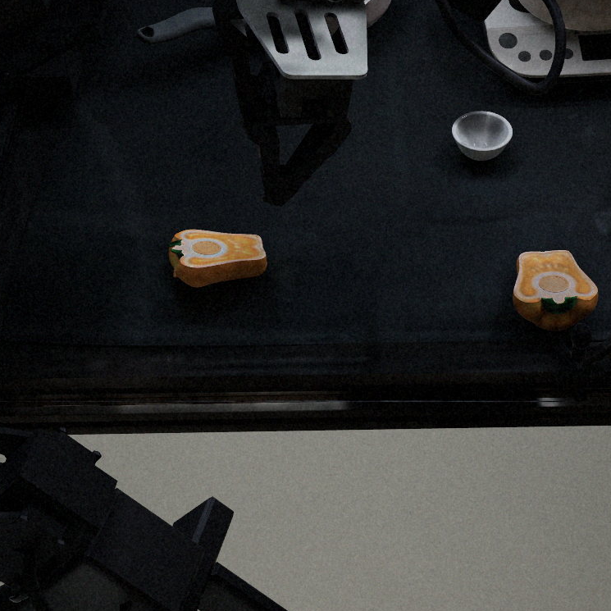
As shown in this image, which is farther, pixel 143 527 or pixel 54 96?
pixel 54 96

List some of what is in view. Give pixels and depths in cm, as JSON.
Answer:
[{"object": "pan", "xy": [174, 24], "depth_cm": 92.1}, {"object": "small round container", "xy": [490, 133], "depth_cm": 88.0}]

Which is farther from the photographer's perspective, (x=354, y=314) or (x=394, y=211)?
(x=394, y=211)

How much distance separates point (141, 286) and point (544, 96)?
1.039 ft

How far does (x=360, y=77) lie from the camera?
2.095ft

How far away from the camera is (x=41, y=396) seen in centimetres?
77.6

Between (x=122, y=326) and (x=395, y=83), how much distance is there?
28.2 centimetres

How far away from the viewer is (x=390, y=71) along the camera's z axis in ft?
3.082

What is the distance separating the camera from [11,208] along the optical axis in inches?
33.90

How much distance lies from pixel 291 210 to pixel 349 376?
140mm

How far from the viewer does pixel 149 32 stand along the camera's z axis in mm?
923

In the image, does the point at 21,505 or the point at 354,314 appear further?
the point at 354,314

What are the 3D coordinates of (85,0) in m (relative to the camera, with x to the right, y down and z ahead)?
(-0.158, -0.219, 0.944)

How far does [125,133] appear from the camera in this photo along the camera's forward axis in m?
0.905

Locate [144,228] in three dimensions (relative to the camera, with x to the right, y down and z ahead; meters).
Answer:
(-0.103, -0.049, 0.843)

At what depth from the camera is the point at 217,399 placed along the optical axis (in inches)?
30.55

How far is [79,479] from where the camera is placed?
1.434ft

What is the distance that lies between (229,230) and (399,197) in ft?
0.371
